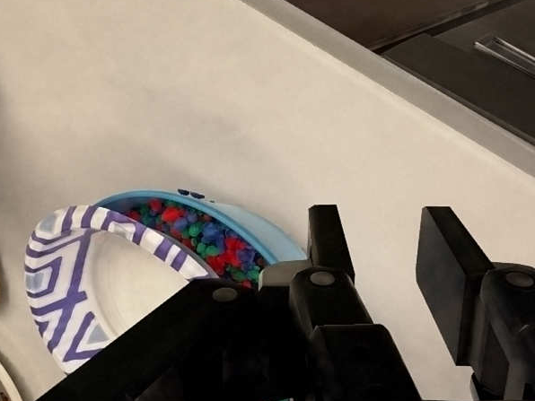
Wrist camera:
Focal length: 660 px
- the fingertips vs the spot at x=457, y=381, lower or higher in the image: higher
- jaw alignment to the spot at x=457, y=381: right 79 millimeters, then down 145 millimeters
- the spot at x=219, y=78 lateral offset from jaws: left 48 millimeters
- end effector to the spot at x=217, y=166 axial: 209 millimeters
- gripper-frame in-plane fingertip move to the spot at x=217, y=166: left 49 millimeters, then down 53 millimeters
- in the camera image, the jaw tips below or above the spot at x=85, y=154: below
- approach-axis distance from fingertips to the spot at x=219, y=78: 209 millimeters
